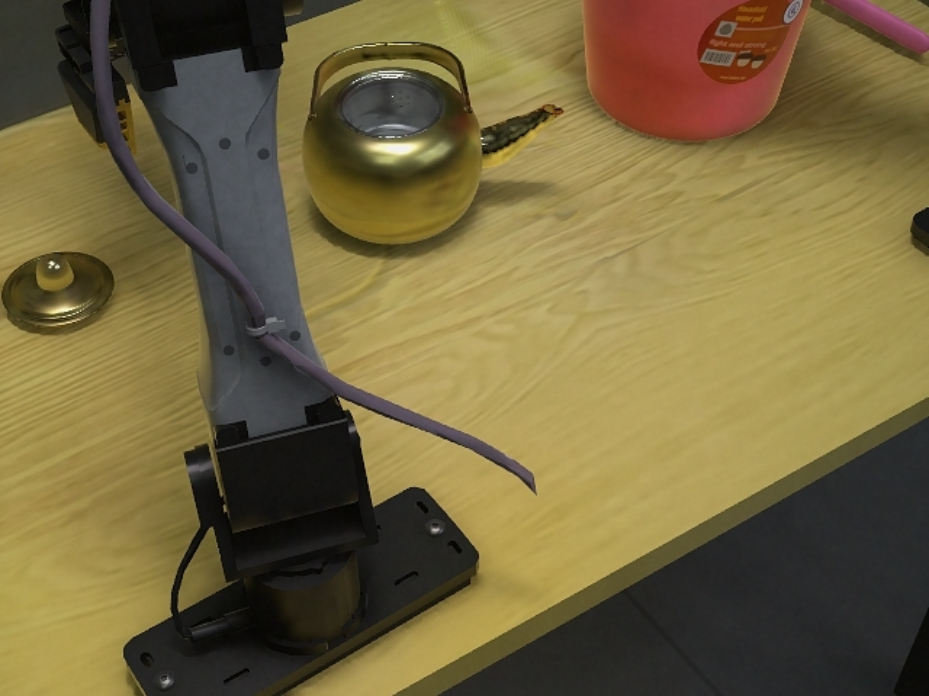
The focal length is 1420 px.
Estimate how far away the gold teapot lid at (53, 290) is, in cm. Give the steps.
True size ≈ 7.7 cm
Endpoints: (4, 307), (111, 271)
Size in pixels = sqrt((111 - 4)^2 + (307 - 271)^2) = 113 px
Depth = focal length * true size / size in pixels = 1420 * 7.7 / 113 = 96.8 cm
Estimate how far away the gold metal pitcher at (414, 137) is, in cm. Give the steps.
True size ≈ 15.6 cm
Endpoints: (363, 240), (456, 56)
Size in pixels = sqrt((456 - 363)^2 + (240 - 56)^2) = 206 px
Depth = focal length * true size / size in pixels = 1420 * 15.6 / 206 = 107.5 cm
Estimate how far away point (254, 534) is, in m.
0.742
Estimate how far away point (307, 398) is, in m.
0.692
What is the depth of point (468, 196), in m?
1.016
